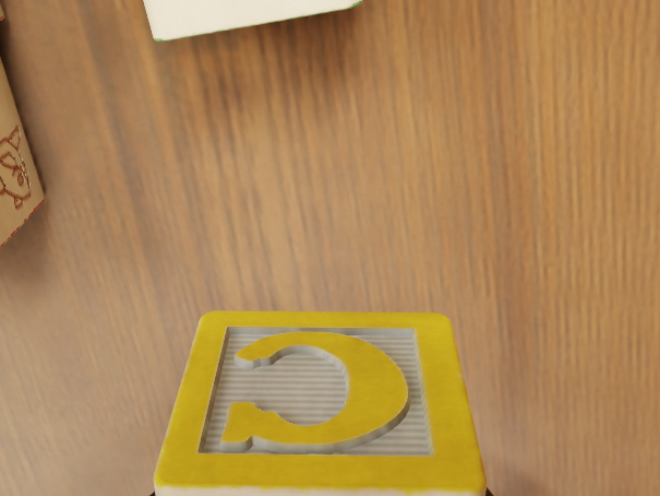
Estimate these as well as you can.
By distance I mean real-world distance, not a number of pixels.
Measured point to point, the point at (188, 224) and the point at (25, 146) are 33 mm apart.
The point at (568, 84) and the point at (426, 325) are 68 mm apart.
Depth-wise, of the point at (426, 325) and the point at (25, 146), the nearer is the point at (426, 325).
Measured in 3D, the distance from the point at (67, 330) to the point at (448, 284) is 80 mm.
